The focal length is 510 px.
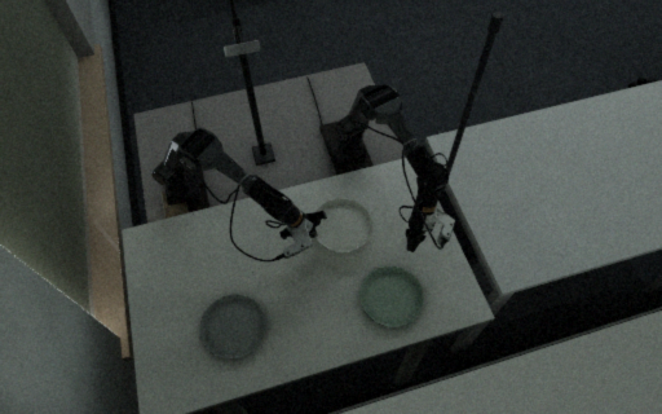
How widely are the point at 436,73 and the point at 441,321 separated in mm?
1890

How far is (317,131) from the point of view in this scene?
184.1cm

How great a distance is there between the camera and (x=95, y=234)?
2.018 m

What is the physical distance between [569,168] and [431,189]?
2.267 ft

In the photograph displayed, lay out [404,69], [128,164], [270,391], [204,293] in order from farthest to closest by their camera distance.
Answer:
[404,69] > [128,164] > [270,391] > [204,293]

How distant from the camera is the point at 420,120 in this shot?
9.045 ft

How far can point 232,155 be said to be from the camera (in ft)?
5.869

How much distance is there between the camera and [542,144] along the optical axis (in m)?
1.743

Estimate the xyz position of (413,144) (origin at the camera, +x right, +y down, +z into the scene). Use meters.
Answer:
(0.211, -0.161, 1.297)

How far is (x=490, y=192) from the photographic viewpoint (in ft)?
5.401

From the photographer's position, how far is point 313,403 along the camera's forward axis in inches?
79.58

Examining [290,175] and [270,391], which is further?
[270,391]

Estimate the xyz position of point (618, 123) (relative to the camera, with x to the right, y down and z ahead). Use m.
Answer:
(1.018, -0.295, 1.787)

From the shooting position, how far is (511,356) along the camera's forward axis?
2.073 meters

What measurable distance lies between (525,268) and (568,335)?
772 millimetres

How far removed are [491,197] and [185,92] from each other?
1942 millimetres

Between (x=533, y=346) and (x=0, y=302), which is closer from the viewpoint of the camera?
(x=0, y=302)
